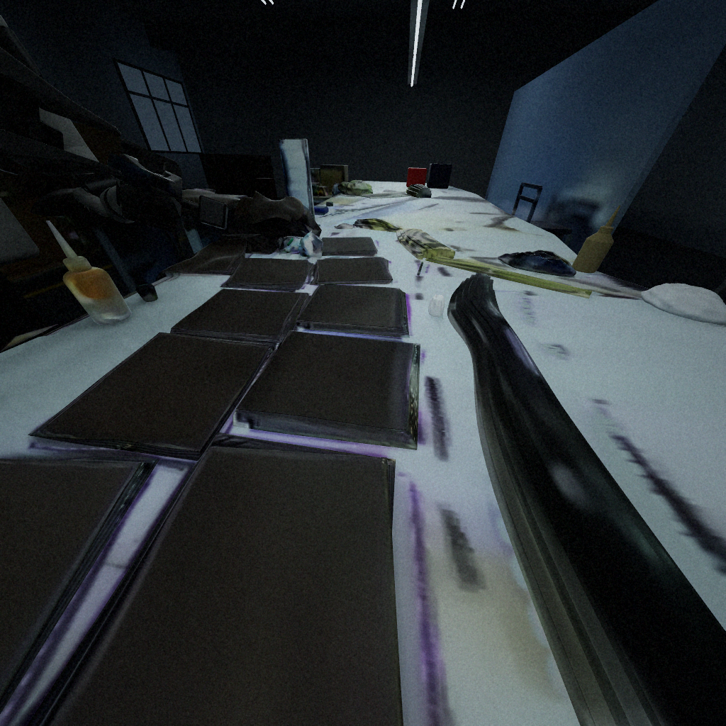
Query: How far back from the lens is the point at [20, 690]?
A: 2 centimetres
B: 8 centimetres
C: 4 centimetres
D: 16 centimetres
Result: D: 16 centimetres
Query: How far back from the lens is the squeeze bottle seen at [84, 285]?
A: 206 centimetres
B: 95 centimetres
C: 44 centimetres
Result: C: 44 centimetres
Query: So how far away from us is the point at [110, 519] in this picture?
A: 22 centimetres
B: 6 centimetres
C: 12 centimetres
Result: A: 22 centimetres
Query: Of the point at [154, 373] and the point at [505, 565], which is a longer way from the camera?
A: the point at [505, 565]
B: the point at [154, 373]
Result: B: the point at [154, 373]
Query: Depth to the point at [481, 525], please.
A: 12 centimetres
B: 44 centimetres
C: 23 centimetres
D: 7 centimetres
Result: C: 23 centimetres
Query: checking depth order, the point at [416, 225] or the point at [220, 432] nearer the camera?
A: the point at [220, 432]
B: the point at [416, 225]
Result: A: the point at [220, 432]
Query: Determine the distance from the point at [20, 690] to the squeeze bottle seen at [84, 285].
A: 53 centimetres
B: 29 centimetres
Result: A: 53 centimetres
